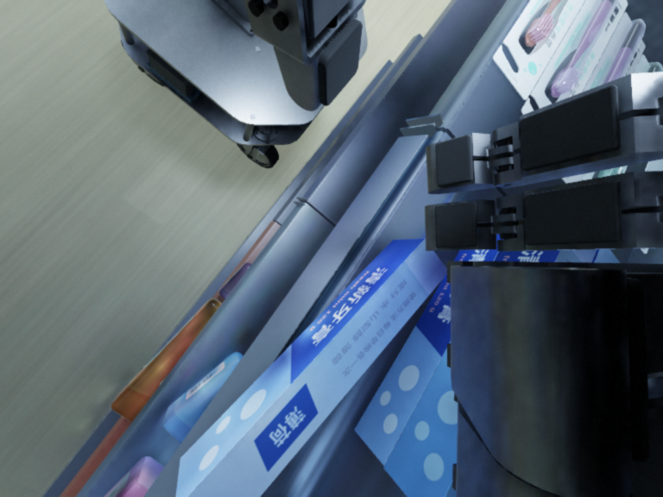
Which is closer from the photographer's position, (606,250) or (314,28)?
(314,28)

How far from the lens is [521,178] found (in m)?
0.123

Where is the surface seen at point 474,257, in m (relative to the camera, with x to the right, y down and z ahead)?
(0.109, 0.007, 0.230)

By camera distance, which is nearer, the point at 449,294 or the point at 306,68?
the point at 306,68

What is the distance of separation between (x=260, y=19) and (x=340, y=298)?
6.09 inches

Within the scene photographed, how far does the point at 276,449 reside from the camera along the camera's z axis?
0.502 ft

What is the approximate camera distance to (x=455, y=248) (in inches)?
5.57

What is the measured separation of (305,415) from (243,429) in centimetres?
3.2

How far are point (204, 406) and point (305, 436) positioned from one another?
383mm

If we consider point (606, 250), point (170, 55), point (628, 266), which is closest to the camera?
point (628, 266)

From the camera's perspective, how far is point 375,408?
20.7 cm

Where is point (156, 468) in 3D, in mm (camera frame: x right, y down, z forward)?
(-272, 342, 469)

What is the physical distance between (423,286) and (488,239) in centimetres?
6.2

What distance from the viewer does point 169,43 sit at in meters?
0.690

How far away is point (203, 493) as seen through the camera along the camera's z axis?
0.140 m

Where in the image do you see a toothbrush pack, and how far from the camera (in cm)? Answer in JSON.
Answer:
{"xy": [534, 45], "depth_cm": 27.5}

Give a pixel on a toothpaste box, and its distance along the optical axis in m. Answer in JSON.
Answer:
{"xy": [423, 347], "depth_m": 0.210}

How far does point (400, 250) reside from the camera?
0.658ft

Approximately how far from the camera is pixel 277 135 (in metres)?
0.917
